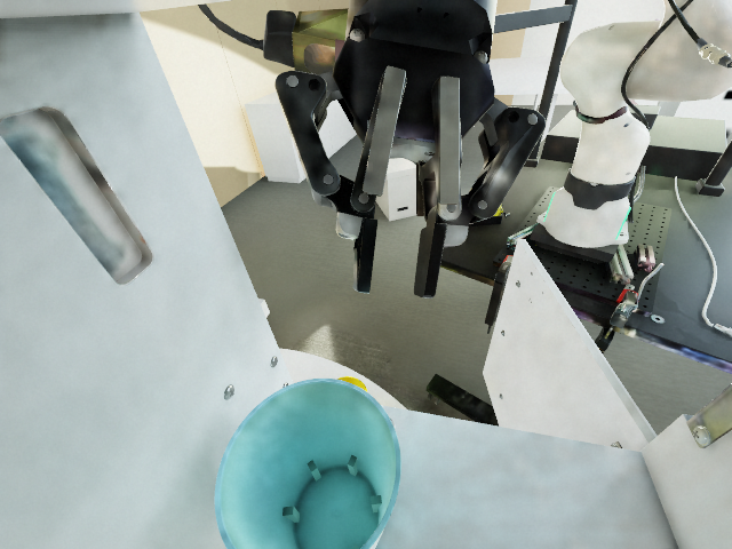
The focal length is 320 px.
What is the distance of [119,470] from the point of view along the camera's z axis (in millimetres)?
113

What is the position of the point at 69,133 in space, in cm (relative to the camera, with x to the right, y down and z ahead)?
(-8.6, -4.1, 9.2)

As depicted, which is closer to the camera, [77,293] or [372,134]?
[77,293]

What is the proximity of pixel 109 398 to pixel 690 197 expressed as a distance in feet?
4.34

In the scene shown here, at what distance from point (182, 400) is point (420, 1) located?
0.654 feet

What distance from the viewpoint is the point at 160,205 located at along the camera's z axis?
0.12 meters

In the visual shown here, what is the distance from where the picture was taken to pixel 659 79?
495mm

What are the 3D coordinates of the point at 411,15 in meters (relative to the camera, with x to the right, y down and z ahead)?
(0.020, -0.116, 0.142)

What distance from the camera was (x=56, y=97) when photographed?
0.280 ft

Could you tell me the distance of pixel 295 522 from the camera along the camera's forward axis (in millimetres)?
184

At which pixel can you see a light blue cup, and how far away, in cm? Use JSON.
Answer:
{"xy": [302, 446], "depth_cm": 18.5}

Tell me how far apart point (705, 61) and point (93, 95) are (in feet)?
2.35

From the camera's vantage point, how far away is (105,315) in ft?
0.34

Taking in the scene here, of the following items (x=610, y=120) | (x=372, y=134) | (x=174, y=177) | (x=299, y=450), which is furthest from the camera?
(x=610, y=120)

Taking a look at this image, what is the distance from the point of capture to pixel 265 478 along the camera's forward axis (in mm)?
164

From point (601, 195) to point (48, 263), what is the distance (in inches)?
31.24

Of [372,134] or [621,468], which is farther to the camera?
[621,468]

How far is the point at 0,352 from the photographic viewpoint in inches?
3.10
